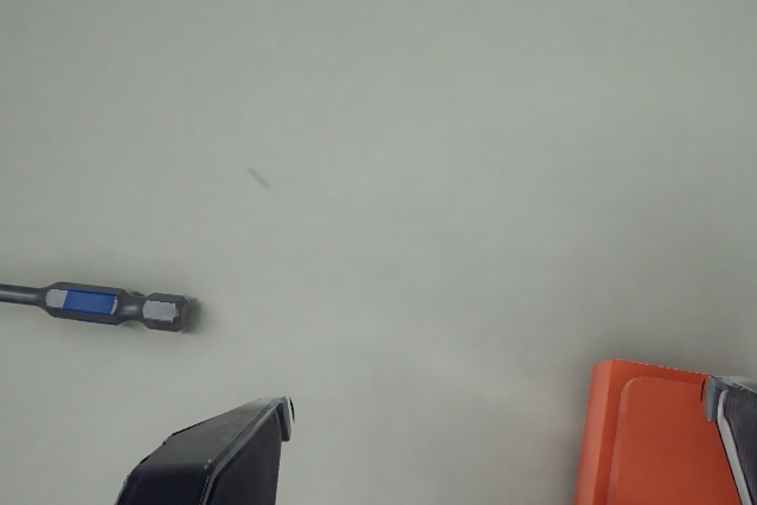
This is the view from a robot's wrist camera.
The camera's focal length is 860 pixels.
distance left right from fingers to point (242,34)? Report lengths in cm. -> 4.5 to the left
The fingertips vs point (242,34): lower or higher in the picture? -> lower
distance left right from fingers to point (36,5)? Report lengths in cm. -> 8.9 to the left
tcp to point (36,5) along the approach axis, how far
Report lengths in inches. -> 4.0
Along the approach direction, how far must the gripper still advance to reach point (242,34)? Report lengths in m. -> 0.095
